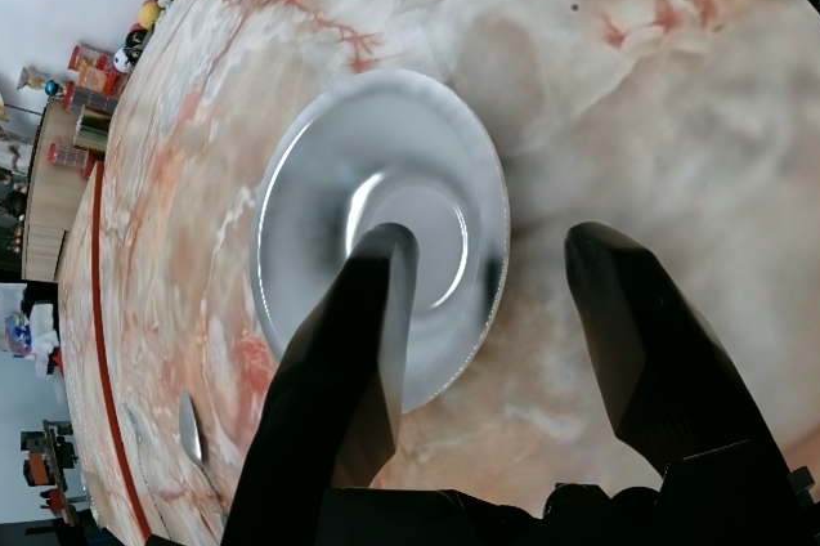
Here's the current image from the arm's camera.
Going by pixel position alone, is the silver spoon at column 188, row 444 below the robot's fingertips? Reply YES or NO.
YES.
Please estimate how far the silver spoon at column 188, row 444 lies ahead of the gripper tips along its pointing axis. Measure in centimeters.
About 3.8 cm along the axis.
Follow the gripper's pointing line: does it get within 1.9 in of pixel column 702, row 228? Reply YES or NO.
NO
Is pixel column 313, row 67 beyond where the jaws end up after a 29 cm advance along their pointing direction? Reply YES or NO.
NO
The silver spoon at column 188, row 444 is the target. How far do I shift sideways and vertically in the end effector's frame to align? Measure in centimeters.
Go 23.8 cm to the left and 23.0 cm down.
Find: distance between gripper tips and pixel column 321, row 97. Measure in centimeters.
9.8 cm, roughly.
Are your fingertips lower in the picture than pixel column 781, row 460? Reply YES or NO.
NO.
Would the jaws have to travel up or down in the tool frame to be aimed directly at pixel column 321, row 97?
To aim directly at pixel column 321, row 97, the end effector must shift, in its own frame, up.
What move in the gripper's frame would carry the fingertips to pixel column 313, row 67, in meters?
In the end effector's own frame, reaching pixel column 313, row 67 takes a move of 0.098 m to the left, 0.025 m up and 0.159 m forward.
